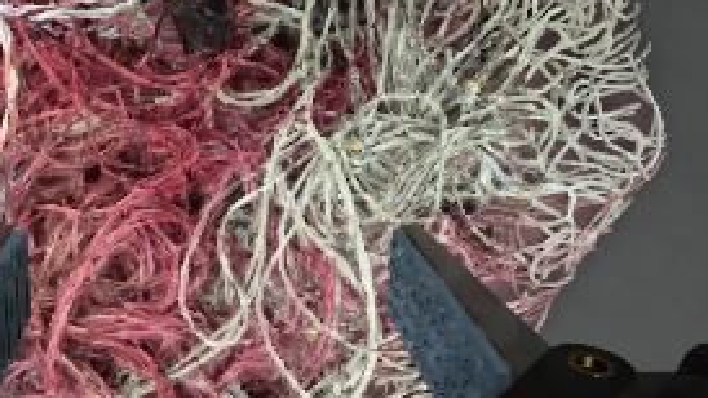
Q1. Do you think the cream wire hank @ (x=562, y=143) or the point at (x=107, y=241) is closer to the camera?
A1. point at (x=107, y=241)

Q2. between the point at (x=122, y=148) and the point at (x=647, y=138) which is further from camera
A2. point at (x=647, y=138)

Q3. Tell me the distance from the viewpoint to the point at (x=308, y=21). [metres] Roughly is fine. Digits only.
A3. 0.28

